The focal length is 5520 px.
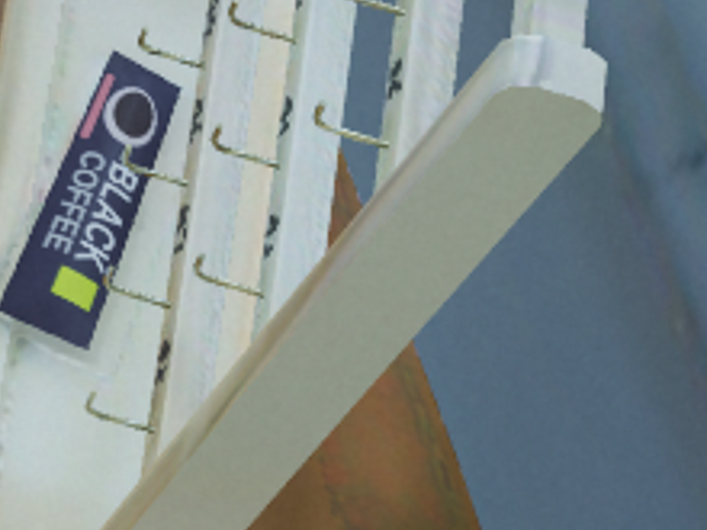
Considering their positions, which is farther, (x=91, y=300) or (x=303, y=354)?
(x=91, y=300)

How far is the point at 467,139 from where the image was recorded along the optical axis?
1.301 metres

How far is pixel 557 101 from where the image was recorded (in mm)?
1283

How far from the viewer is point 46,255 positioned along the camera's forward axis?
1.642m

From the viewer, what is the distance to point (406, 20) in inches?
55.17

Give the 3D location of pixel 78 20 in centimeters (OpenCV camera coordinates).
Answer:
(-8.4, -7.5, 169.2)

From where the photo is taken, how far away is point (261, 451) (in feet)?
4.743

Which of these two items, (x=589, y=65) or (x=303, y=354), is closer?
(x=589, y=65)

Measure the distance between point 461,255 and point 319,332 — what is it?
0.056m

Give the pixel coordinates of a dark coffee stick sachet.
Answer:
(62, 300)

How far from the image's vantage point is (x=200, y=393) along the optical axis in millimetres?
1532

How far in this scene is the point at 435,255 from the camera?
1350mm

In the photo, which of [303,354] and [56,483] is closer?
[303,354]

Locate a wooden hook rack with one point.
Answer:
[59,467]

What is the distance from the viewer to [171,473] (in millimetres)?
1466

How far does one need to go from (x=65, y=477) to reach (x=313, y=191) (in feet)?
0.614

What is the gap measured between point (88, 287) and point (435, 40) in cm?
27.2

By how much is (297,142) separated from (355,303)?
11.0cm

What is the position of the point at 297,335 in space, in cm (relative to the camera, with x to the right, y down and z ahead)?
(-1.4, 1.8, 139.1)
